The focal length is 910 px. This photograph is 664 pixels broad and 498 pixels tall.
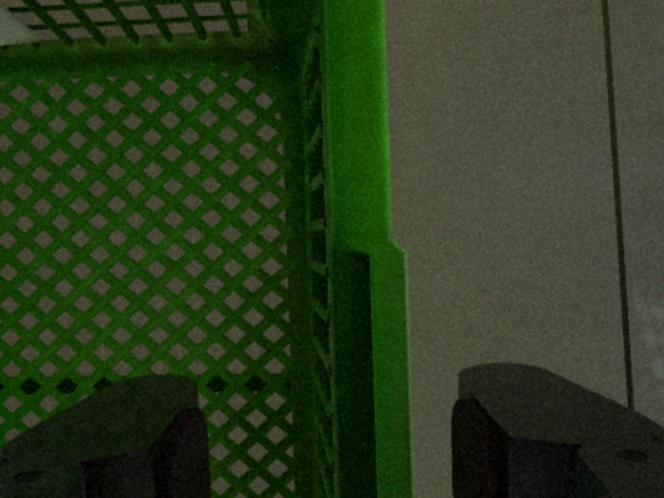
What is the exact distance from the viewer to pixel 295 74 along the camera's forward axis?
10.98 inches

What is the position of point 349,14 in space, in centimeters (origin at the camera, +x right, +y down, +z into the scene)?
(0.4, -4.9, 18.9)

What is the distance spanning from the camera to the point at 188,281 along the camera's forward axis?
11.42 inches

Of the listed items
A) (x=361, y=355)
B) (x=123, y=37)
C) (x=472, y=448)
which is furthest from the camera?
(x=123, y=37)

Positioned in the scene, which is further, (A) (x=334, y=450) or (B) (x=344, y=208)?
(A) (x=334, y=450)

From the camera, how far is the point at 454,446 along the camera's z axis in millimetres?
196

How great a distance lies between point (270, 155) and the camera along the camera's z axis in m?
0.288

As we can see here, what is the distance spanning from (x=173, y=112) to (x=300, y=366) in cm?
9.0

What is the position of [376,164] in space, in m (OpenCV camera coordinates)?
(0.009, -0.017, 0.189)

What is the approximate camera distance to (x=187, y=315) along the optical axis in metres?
0.290

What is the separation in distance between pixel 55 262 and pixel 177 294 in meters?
0.042

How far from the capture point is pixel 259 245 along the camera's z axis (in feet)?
0.946

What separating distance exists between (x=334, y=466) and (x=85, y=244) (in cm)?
12.5

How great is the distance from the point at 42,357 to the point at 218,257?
66 millimetres

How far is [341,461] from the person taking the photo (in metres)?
0.205

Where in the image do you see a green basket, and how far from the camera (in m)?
(299, 39), 0.261 m

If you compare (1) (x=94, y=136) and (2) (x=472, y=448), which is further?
(1) (x=94, y=136)

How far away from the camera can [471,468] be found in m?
0.182
